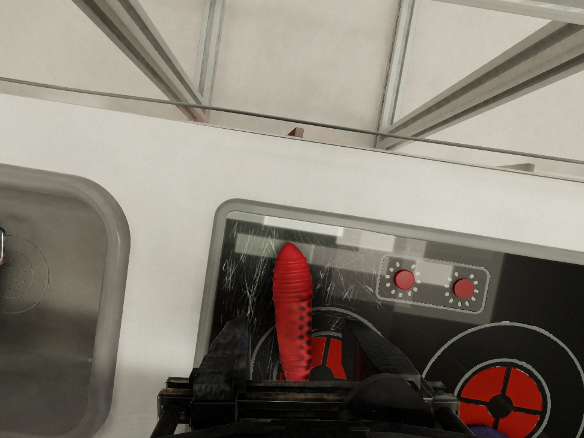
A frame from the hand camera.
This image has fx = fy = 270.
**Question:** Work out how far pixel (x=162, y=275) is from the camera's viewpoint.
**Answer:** 0.164 metres

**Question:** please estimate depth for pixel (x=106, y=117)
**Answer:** 0.156 metres

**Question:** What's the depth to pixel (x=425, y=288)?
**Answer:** 0.174 metres

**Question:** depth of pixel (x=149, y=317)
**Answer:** 0.165 metres

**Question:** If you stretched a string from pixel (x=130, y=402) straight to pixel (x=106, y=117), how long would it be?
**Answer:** 0.182 metres

